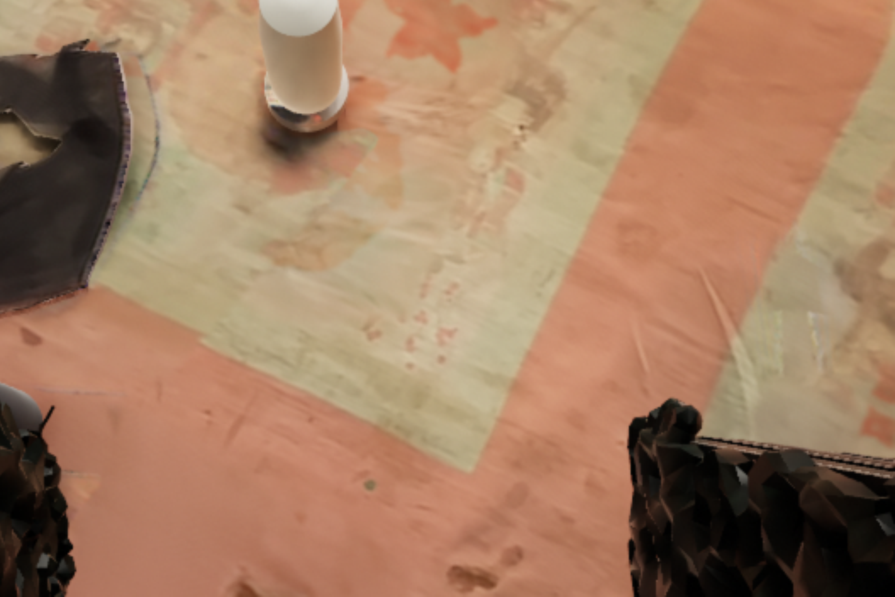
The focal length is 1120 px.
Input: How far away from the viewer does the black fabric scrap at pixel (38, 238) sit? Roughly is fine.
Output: 38 centimetres
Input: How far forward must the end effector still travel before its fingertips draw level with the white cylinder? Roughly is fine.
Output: 26 centimetres
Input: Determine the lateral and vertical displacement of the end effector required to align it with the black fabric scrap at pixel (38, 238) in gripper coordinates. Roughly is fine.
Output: 11 centimetres left; 6 centimetres down
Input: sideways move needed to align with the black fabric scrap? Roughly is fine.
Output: 11 centimetres left
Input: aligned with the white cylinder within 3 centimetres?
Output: yep
